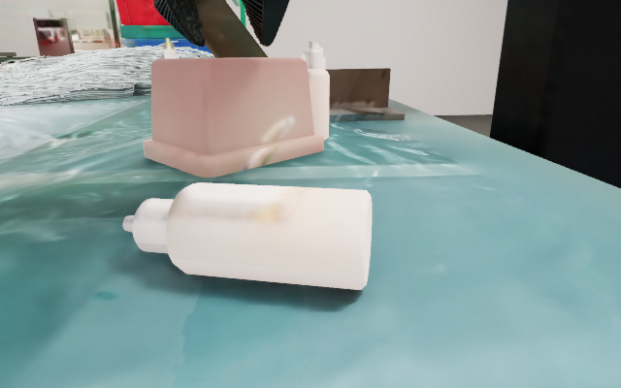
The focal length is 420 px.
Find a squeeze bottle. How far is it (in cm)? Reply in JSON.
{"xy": [207, 227], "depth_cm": 15.7}
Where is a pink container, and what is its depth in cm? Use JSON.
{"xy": [227, 105], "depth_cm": 32.0}
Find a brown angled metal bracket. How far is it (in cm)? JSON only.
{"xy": [352, 105], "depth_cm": 62.6}
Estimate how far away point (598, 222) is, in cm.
22.9
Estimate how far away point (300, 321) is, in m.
0.146
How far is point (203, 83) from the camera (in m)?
0.304
